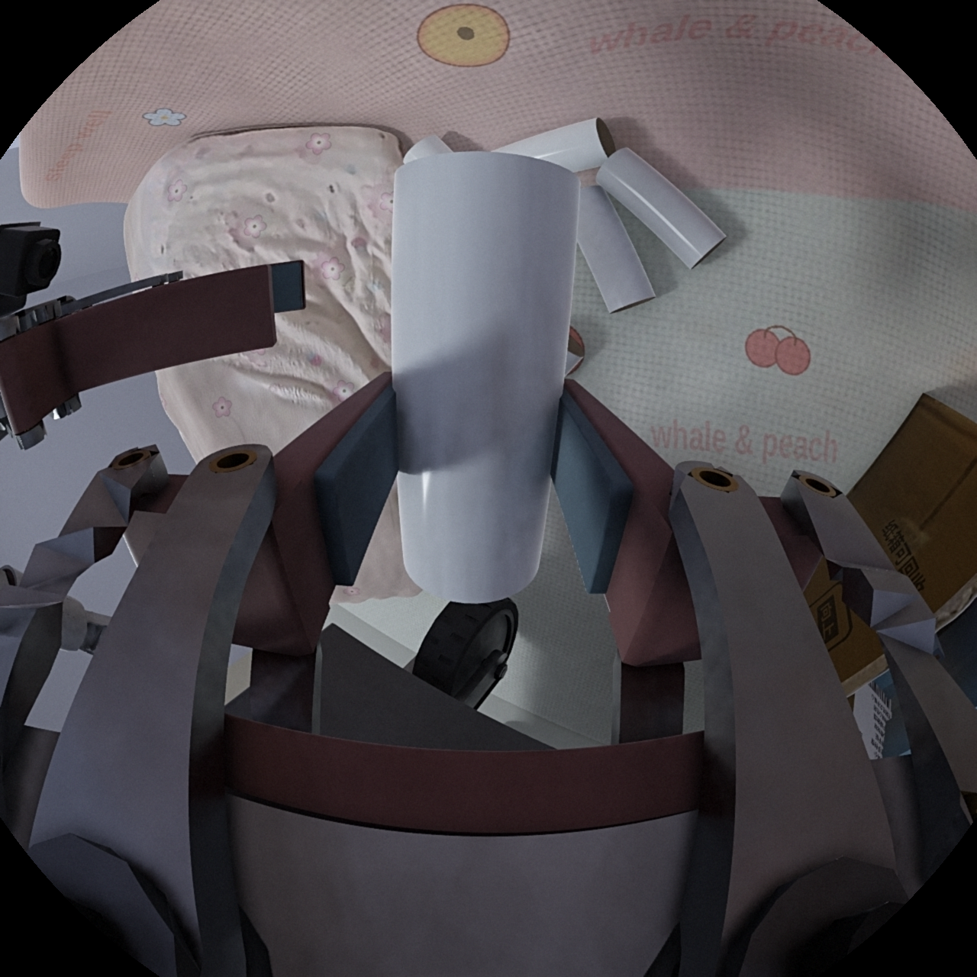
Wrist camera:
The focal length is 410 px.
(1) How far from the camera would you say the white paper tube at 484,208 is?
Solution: 5.9 centimetres
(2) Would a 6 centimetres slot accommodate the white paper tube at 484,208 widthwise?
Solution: yes
